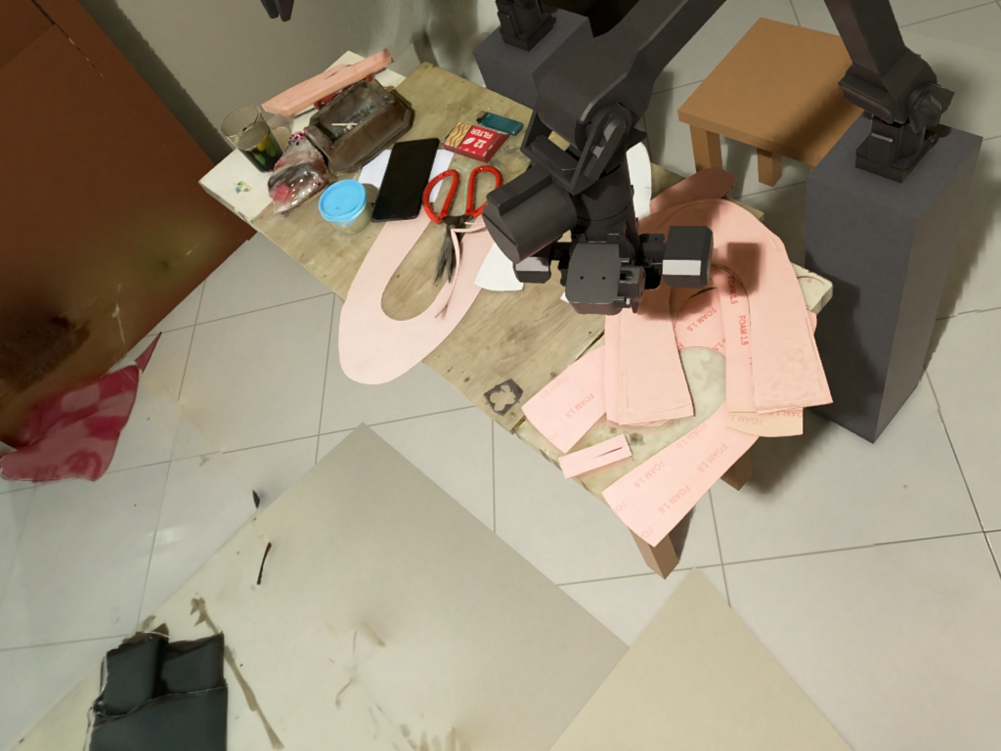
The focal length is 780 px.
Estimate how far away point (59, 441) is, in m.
2.01
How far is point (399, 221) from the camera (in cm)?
114.9
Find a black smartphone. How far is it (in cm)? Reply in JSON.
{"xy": [399, 192], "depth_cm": 117.3}
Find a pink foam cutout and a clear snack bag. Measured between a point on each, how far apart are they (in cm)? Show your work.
Pink foam cutout: at (695, 186), depth ≈ 101.0 cm
Clear snack bag: at (286, 190), depth ≈ 121.2 cm
Difference in the image plane ≈ 58.2 cm
Depth difference = 121.2 - 101.0 = 20.2 cm
Total distance = √(difference in the image plane² + depth difference²) = √(58.2² + 20.2²) = 61.6 cm
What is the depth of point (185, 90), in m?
2.05
